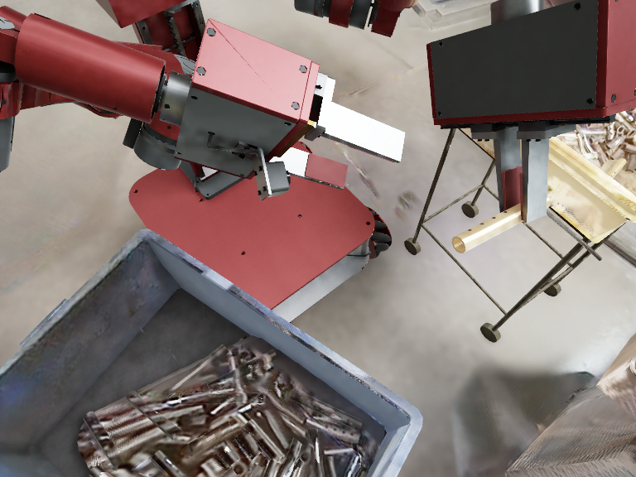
<question>Say the depth of the metal stand located at column 468, row 209. Roughly is fine.</question>
<answer>approx. 1.61 metres</answer>
<question>From where this photo was taken, how far away is the pale yellow-tan tube located at column 507, row 218? Roughly is fine.</question>
<answer>approx. 0.36 metres</answer>
<question>Need depth of the surface at column 626, row 117 from the camera. Roughly is fine.</question>
<answer>approx. 0.93 metres</answer>
<question>What's the distance between the heaped tube located at column 92, row 425 and the metal stand located at column 468, row 209? Roughly is fine.</question>
<answer>approx. 1.38 metres</answer>
<question>For this image, determine the depth of the surface at column 213, row 241. Roughly is fine.</question>
<answer>approx. 1.21 metres</answer>
